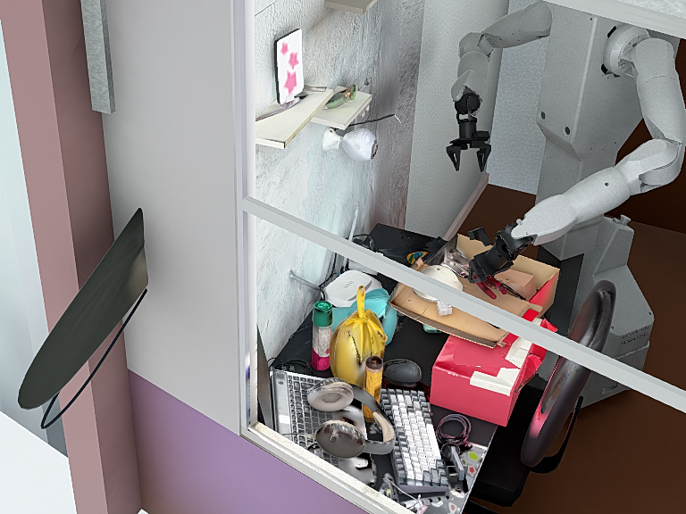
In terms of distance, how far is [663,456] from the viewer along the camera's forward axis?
3.582m

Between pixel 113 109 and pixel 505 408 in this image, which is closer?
pixel 113 109

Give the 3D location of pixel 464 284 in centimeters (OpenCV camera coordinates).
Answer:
(34.5, 7.8, 287.9)

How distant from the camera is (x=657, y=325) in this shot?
4.222m

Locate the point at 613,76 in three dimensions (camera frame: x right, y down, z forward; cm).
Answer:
(82.6, -55.3, 308.8)

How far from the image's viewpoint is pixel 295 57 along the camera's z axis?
7.914ft

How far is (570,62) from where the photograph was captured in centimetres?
306.4

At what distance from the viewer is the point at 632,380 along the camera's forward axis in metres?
1.382

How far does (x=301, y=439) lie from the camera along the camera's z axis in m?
2.391

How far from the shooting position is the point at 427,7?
136.43 inches

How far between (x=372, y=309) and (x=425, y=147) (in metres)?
1.269

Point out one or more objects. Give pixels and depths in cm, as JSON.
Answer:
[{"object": "headphones", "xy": [337, 391], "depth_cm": 244.0}, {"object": "white rounded fixture", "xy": [357, 139], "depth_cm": 280.0}]

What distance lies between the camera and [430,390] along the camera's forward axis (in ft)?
8.609

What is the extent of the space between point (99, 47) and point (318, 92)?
837 millimetres

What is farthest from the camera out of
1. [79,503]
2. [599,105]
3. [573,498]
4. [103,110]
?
[573,498]

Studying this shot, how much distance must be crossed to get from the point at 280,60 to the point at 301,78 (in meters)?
0.107

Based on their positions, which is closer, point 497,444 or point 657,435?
point 497,444

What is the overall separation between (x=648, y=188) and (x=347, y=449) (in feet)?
3.513
